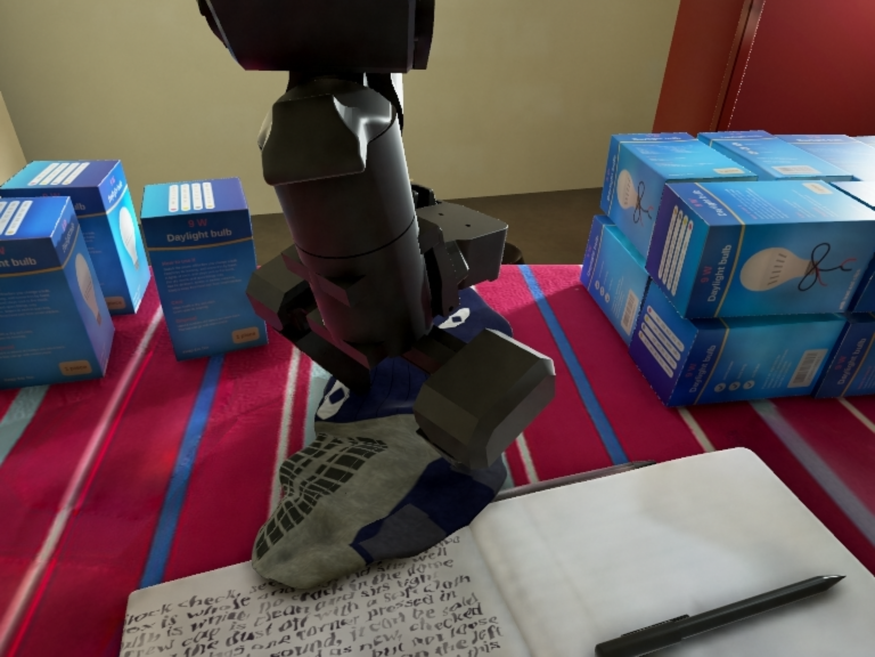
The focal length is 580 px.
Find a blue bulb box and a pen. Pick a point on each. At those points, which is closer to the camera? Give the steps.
Blue bulb box: at (209, 270), depth ≈ 41.1 cm
Pen: at (500, 495), depth ≈ 33.3 cm
Depths: 33.3 < 41.1
Closer to the camera: pen
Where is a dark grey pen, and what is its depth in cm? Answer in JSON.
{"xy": [801, 591], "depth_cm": 28.0}
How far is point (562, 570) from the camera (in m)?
0.293
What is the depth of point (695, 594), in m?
0.284
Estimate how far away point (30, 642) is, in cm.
26.5
